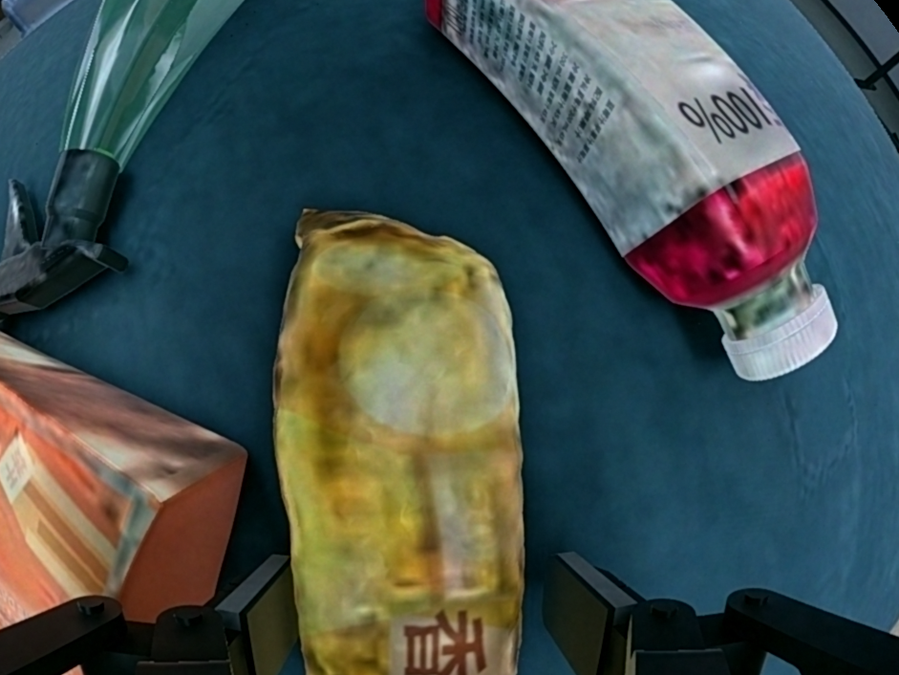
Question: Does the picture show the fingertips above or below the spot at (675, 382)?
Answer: below

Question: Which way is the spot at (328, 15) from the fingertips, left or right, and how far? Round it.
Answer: left by 0.04 m

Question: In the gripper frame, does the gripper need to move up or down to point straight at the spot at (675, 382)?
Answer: up

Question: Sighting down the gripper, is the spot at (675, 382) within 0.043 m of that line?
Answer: no

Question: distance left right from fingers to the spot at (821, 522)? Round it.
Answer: right by 0.18 m

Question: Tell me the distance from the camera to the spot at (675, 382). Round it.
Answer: 0.11 m

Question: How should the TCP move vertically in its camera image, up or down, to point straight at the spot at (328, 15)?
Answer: up

